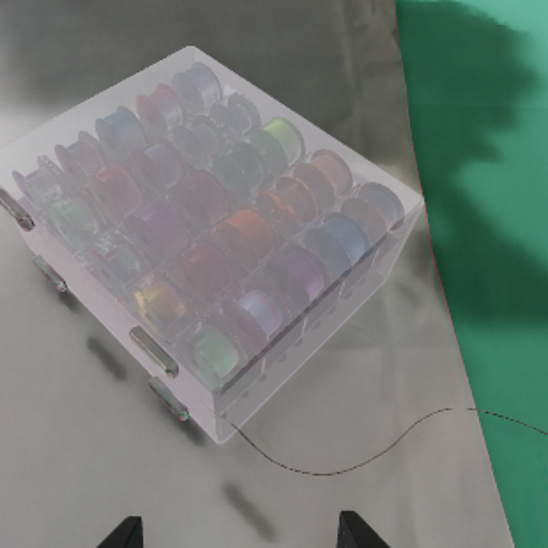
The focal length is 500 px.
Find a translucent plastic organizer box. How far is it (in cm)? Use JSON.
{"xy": [253, 193], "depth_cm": 16.7}
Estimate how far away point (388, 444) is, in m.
0.175
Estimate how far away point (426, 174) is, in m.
0.250
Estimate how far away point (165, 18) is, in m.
0.308
